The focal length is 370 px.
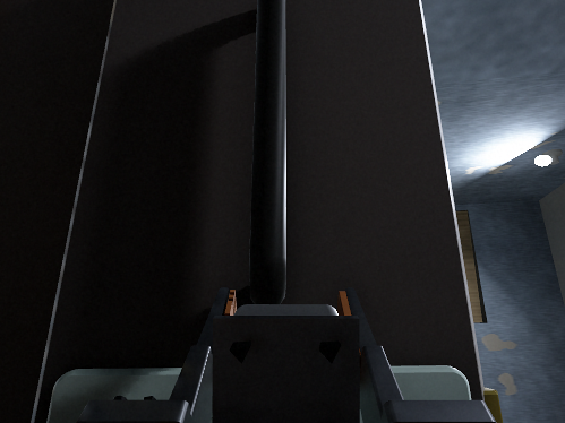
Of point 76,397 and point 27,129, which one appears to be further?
point 27,129

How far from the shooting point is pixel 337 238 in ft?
0.652

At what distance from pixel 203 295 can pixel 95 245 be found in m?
0.063

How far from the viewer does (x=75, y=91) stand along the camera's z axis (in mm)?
318

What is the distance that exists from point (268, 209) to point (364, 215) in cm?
6.1

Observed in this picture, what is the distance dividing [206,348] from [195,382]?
0.045ft

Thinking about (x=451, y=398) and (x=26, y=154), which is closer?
(x=451, y=398)

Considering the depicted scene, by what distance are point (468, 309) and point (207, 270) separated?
137 mm

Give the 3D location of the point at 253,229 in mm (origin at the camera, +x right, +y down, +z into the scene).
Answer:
(-14, 8, 173)

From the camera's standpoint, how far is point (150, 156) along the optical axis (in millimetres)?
211

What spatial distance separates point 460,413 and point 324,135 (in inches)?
6.35

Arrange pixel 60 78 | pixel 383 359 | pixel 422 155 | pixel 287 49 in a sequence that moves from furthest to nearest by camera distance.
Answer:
pixel 60 78
pixel 287 49
pixel 422 155
pixel 383 359

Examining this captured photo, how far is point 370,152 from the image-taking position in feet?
0.709

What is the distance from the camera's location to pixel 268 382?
6.7cm

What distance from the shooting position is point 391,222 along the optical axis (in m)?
0.203

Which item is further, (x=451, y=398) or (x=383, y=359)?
(x=451, y=398)

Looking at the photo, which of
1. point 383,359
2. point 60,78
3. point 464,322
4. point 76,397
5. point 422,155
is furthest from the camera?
point 60,78

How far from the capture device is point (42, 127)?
31.2 centimetres

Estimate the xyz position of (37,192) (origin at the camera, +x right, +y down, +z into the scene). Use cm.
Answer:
(-19.2, -1.5, 29.1)

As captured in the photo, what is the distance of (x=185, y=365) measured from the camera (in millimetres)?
115

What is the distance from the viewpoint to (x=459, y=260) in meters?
0.197

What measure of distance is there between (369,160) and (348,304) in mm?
98

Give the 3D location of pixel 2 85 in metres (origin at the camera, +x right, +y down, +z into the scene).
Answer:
(-0.255, -0.116, 0.337)
